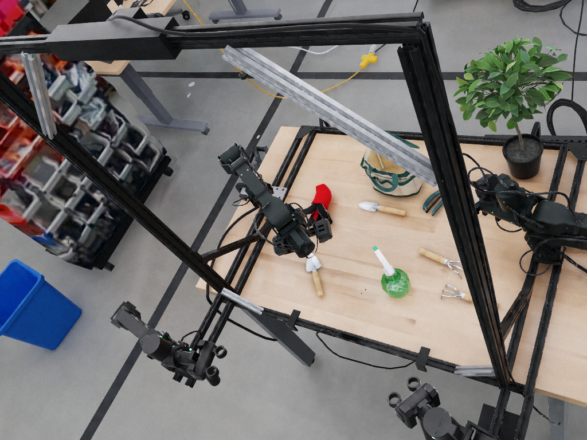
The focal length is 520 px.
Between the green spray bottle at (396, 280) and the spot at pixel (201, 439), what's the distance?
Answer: 1.53 meters
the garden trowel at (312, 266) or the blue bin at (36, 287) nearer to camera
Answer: The garden trowel
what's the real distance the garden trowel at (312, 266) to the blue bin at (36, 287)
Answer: 1.97 meters
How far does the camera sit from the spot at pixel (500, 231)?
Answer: 1.51 meters
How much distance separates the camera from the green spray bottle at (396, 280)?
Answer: 1.47 meters
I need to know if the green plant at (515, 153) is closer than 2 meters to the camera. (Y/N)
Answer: Y
